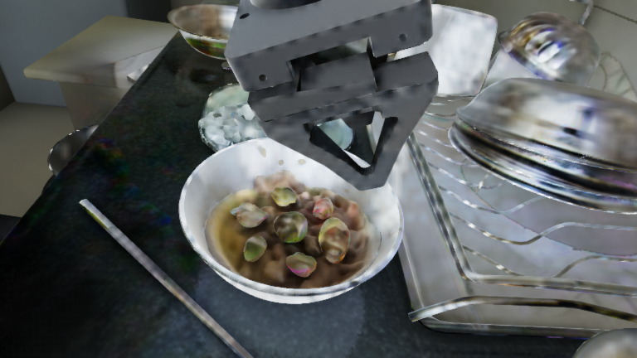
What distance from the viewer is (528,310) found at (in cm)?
27.3

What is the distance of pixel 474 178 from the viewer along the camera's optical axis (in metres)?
0.402

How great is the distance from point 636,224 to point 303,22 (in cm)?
45.1

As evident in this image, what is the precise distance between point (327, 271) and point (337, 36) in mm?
174

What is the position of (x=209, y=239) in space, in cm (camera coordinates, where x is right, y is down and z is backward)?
(-7.3, 4.1, -23.6)

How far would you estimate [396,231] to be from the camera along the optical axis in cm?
23.6

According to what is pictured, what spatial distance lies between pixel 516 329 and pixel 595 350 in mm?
45

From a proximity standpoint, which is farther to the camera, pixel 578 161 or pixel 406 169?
pixel 406 169

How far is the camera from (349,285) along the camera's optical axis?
0.195 metres

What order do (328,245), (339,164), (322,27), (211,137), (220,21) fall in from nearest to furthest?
(322,27)
(339,164)
(328,245)
(211,137)
(220,21)

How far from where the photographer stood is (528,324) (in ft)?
0.863

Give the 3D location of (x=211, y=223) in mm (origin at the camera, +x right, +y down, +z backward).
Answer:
(-76, 31, -250)

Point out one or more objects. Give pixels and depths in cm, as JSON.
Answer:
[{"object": "shiny metal bowl", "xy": [556, 40], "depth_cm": 40.0}, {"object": "metal dish rack", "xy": [448, 230], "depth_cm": 24.2}]

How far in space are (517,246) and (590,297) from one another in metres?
0.065

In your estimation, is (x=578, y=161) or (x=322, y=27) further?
(x=578, y=161)

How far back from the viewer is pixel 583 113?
0.861 ft

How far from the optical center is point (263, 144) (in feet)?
0.966

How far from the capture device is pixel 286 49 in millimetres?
107
